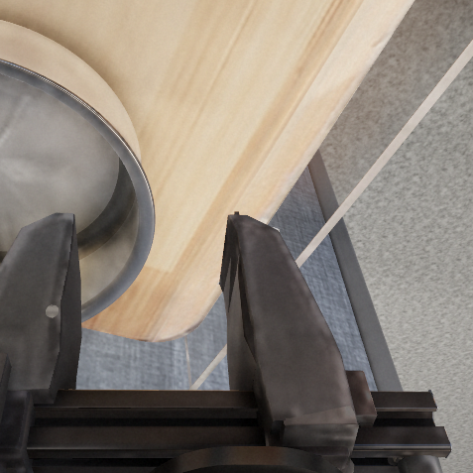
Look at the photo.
1. Is the spot at column 236, row 42 sitting left or right of the fingertips?
right
2. The spot at column 276, row 79: nearer than 4 cm to the end effector's fingertips? (yes/no)
no
3. Where is the spot at column 176, row 8 left-right relative to the gripper fingers, and how far?
0.6 cm right
4. Along the gripper's forward direction, how far do the fingertips have left to the spot at column 236, row 42?
4.7 cm
